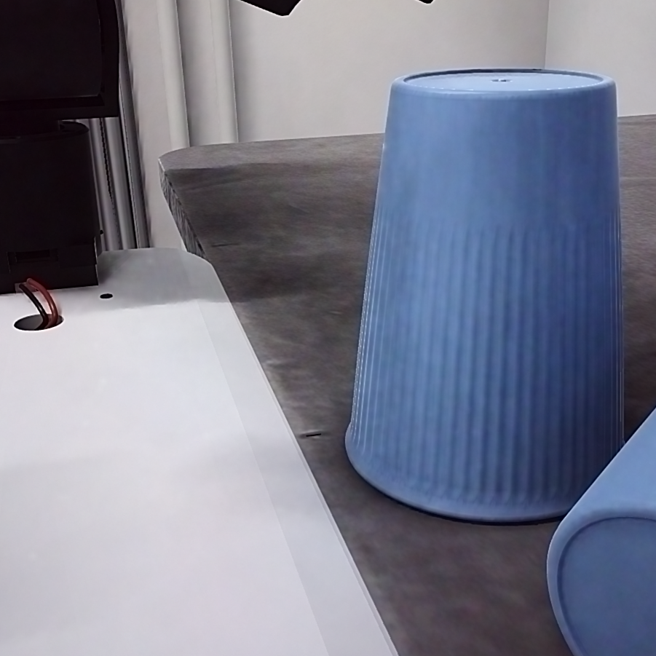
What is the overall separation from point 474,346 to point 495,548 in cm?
5.1

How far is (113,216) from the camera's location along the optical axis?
1.410 metres

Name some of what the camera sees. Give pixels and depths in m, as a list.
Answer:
- blue cup (483, 345): 0.206 m

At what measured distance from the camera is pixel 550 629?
182mm

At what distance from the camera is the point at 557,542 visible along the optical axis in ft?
0.492

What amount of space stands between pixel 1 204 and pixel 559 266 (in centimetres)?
25.8

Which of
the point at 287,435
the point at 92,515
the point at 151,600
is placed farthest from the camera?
the point at 287,435

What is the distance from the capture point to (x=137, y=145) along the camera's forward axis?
1389mm

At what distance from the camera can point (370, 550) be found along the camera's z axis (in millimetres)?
209

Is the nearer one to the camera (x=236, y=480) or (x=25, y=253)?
(x=236, y=480)

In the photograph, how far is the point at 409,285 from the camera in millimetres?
212

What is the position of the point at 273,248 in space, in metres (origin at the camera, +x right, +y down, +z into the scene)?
(-0.029, -0.043, 0.455)

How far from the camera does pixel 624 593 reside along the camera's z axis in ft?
0.468

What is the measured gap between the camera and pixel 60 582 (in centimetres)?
19.4

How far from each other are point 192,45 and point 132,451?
1.230 meters

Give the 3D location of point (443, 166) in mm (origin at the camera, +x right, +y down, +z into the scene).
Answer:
(27, -38, 199)

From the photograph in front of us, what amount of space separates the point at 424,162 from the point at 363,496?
92 mm

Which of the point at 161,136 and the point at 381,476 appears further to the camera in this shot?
the point at 161,136
